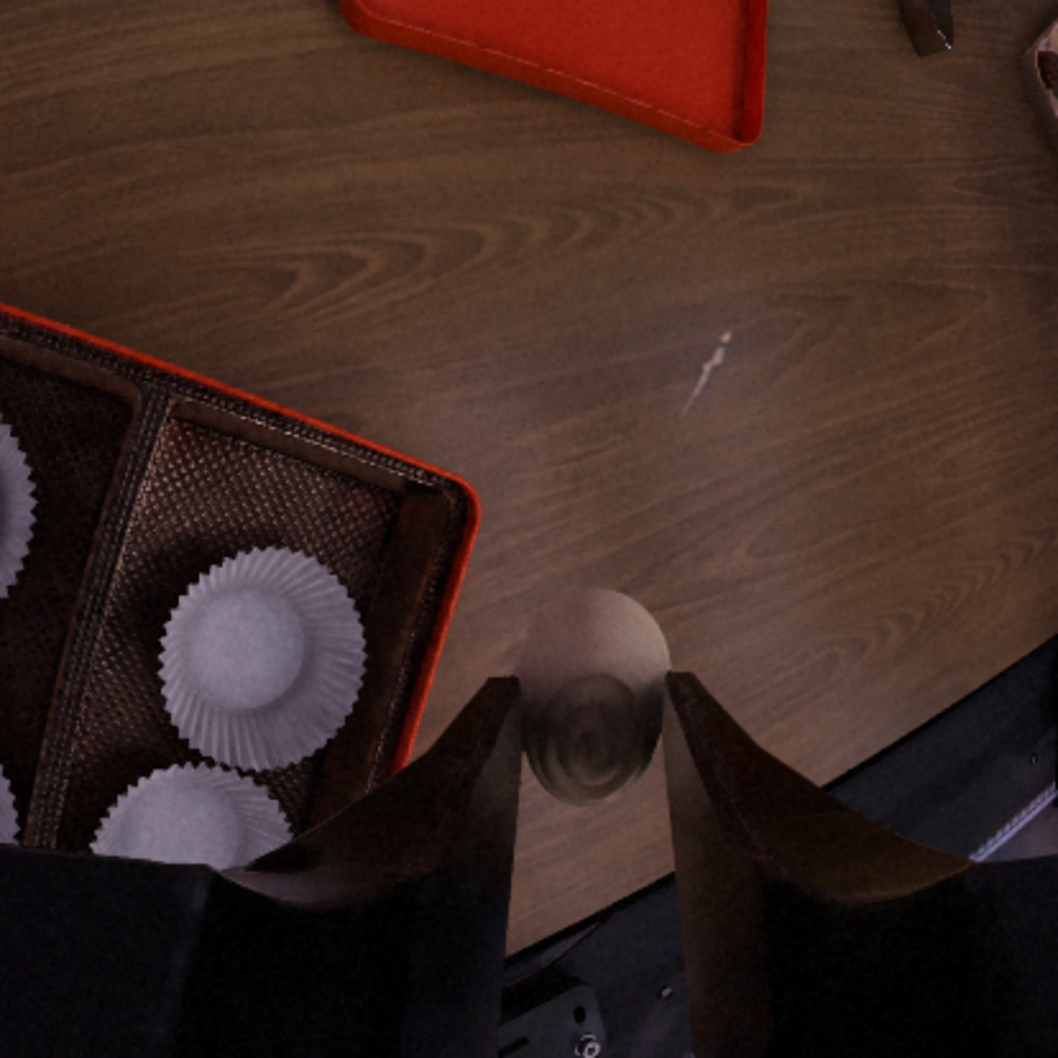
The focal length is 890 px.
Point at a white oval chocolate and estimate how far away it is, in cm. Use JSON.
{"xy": [586, 744], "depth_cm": 14.1}
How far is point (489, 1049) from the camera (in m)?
0.111
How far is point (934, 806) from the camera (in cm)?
51.7
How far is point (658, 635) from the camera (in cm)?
14.5
